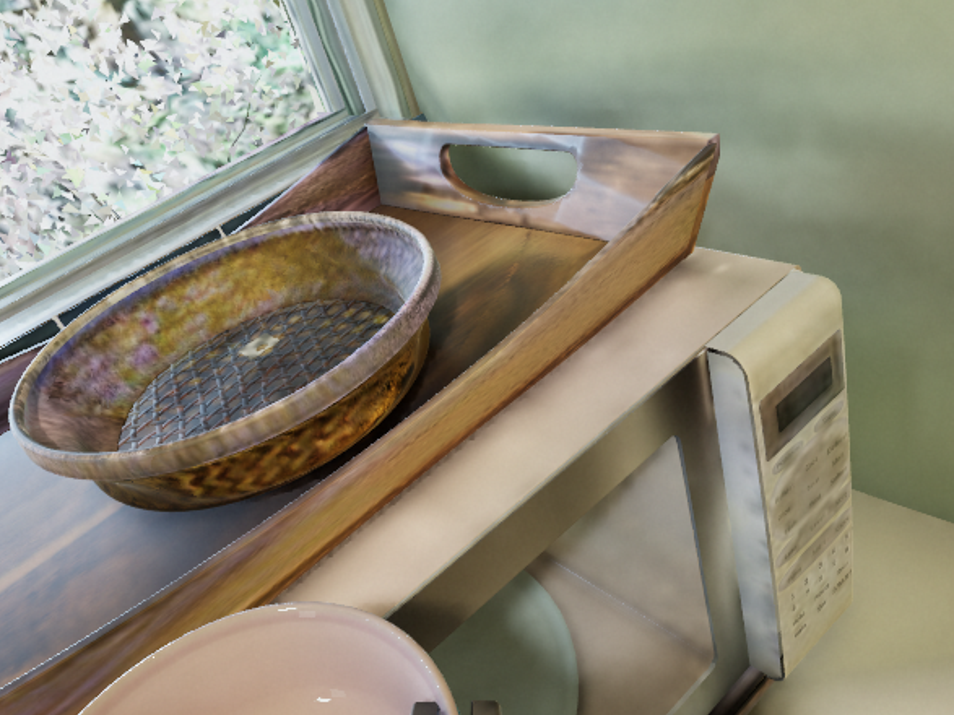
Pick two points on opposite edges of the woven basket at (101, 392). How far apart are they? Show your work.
Real size ≈ 22.0 cm
Edges: (40, 466), (440, 266)
Apparent size = √((440 − 40)² + (466 − 266)²) = 447 px
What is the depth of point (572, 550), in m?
0.63
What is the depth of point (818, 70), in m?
0.52
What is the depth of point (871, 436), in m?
0.67
